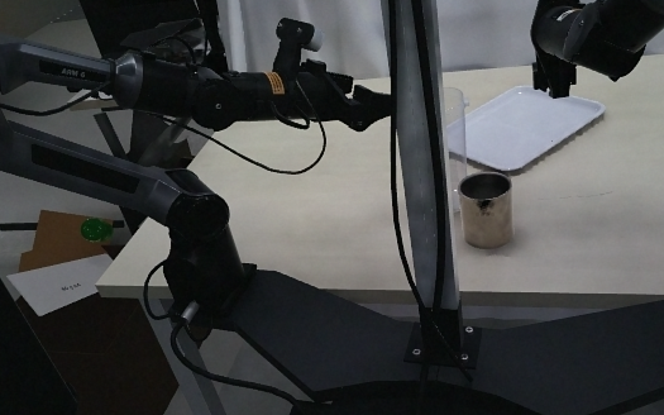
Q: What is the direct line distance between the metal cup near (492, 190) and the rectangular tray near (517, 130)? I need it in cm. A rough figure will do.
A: About 26 centimetres.
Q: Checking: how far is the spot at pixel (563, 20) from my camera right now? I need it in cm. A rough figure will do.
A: About 71 centimetres.
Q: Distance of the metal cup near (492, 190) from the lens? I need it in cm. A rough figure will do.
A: About 90 centimetres.
